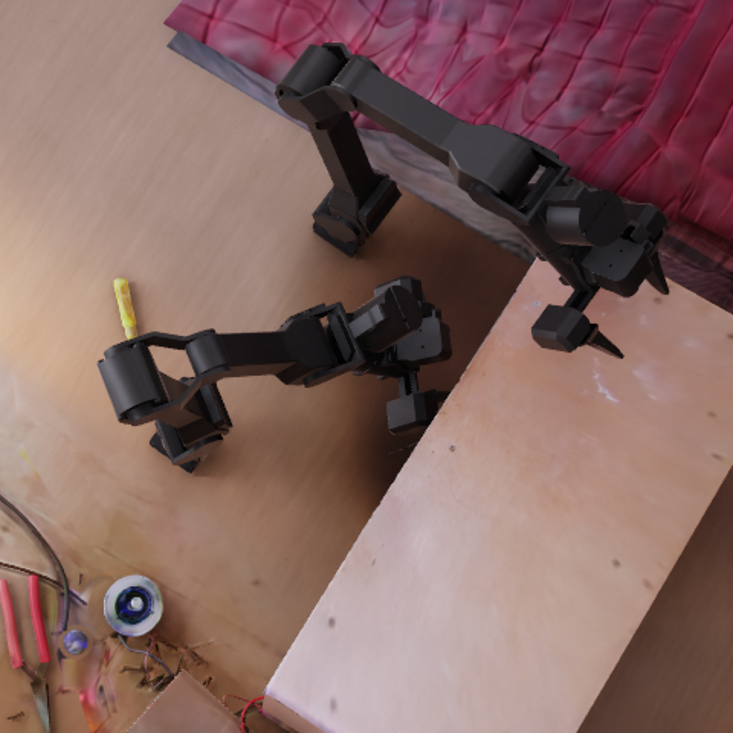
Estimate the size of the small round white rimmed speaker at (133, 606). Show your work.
Physical size ≈ 7.4 cm
Edges: (133, 576), (133, 636)
Size in the image = 636 - 576 = 60 px
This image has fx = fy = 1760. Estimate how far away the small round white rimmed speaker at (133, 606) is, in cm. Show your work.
Distance from the camera = focal length · physical size / size in the image = 1760 · 7.4 / 60 = 217.1 cm
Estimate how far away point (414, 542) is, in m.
1.918
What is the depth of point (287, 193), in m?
2.294
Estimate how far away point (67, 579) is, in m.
2.169
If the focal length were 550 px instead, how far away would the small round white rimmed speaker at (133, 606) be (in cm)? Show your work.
Distance from the camera = focal length · physical size / size in the image = 550 · 7.4 / 60 = 67.8 cm
